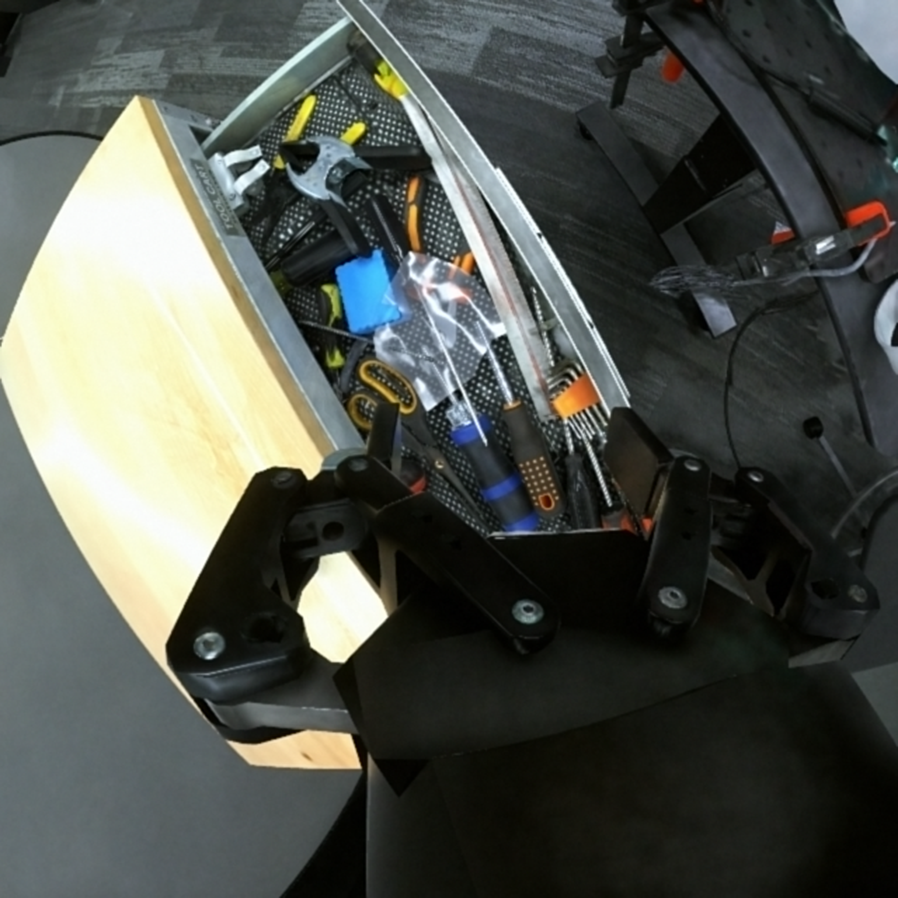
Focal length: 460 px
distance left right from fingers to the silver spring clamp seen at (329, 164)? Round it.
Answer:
11 cm left
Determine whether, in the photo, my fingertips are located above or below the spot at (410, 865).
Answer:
Above
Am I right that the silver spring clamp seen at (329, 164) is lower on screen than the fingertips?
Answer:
No
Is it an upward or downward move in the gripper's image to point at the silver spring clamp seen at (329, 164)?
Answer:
Up
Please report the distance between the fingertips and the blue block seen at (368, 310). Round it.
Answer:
24 cm
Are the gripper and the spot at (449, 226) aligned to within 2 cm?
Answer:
No
